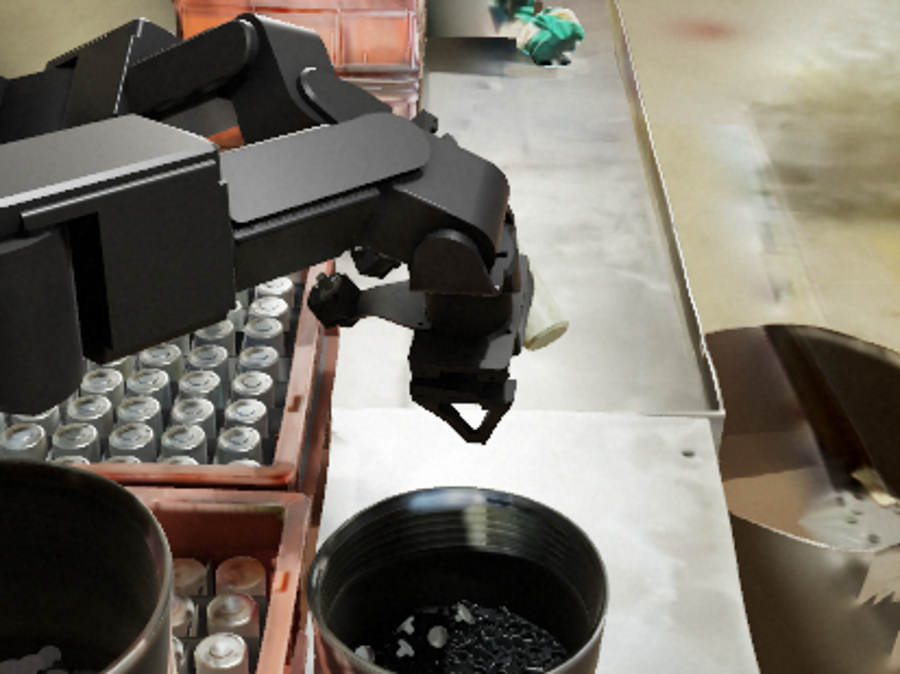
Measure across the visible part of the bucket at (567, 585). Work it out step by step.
Real size ≈ 21.9 cm
Edges: (307, 580), (607, 580)
Apparent size = 607 - 307 = 300 px
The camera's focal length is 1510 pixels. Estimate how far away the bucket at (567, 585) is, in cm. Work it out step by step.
Distance = focal length × real size / apparent size = 1510 × 21.9 / 300 = 110.2 cm
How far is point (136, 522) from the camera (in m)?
0.827
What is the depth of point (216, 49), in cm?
111.8
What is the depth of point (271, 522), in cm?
106.3
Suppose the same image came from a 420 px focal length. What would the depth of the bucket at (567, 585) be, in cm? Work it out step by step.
Distance = focal length × real size / apparent size = 420 × 21.9 / 300 = 30.7 cm
